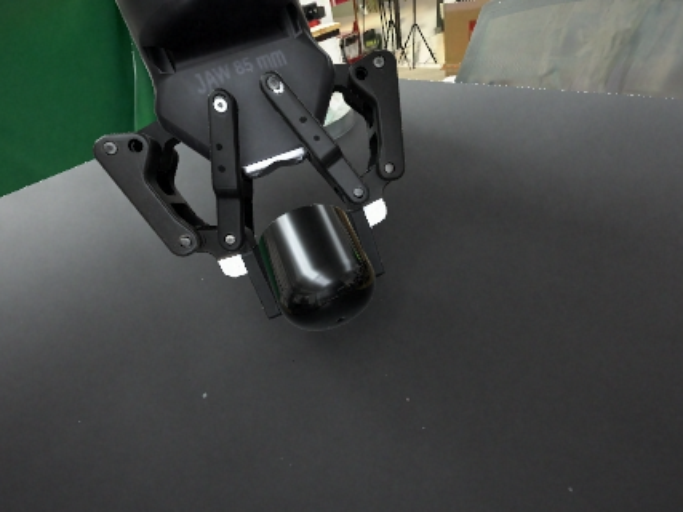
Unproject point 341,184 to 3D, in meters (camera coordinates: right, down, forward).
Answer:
(0.001, -0.034, 0.139)

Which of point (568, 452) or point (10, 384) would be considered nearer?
point (568, 452)

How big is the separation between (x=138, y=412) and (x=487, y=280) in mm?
215

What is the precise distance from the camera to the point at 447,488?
0.111m

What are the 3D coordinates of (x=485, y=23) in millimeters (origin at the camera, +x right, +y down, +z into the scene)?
(312, -499, 603)

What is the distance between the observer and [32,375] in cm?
20.5

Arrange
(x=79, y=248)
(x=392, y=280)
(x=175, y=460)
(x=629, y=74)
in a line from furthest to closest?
(x=629, y=74)
(x=79, y=248)
(x=392, y=280)
(x=175, y=460)

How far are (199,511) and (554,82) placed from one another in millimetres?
745

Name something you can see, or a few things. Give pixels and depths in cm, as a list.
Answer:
- black lid (315, 277): 12.6 cm

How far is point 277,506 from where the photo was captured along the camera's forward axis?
12.1 cm

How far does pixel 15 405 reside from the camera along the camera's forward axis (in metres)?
0.190

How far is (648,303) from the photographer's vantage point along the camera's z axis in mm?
141

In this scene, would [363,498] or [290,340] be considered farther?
[290,340]

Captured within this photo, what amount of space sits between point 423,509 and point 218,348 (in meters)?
0.138

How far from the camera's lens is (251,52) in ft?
0.424

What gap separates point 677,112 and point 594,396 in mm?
313

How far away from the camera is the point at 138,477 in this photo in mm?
142

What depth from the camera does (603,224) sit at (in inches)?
7.20
